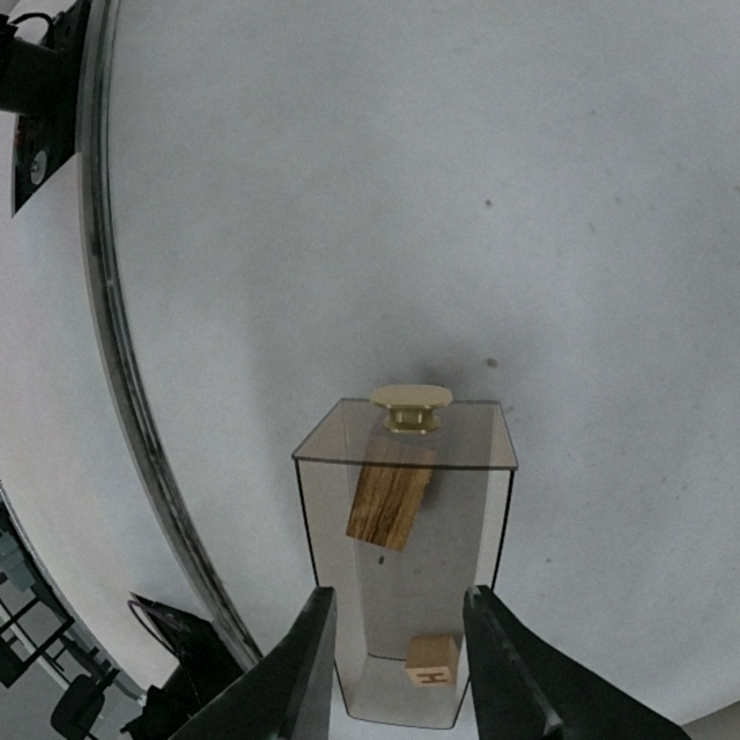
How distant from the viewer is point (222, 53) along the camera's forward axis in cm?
14.6

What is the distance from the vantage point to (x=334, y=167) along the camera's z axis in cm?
15.4

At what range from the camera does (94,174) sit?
20.9 cm

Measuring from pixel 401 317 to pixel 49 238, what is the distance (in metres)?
0.28

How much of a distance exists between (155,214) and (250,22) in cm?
12.9

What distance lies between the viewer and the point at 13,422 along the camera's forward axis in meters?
0.28

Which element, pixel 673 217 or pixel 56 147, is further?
pixel 56 147

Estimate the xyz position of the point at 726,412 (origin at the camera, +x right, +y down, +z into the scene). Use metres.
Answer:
(0.197, 0.023, 0.137)

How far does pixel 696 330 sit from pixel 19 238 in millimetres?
495

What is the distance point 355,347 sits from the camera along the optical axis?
0.572 feet

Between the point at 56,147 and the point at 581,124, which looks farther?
the point at 56,147

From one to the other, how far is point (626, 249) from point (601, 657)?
0.994 ft

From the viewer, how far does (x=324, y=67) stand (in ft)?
0.46

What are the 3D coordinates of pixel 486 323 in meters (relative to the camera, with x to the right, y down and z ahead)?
(0.051, -0.021, 0.158)

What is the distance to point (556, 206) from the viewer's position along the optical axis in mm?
138

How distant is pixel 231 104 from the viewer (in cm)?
15.4

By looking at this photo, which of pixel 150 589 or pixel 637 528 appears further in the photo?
pixel 150 589

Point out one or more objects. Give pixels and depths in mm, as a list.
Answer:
- wood block (397, 498): 155 mm
- wooden cube (435, 665): 186 mm
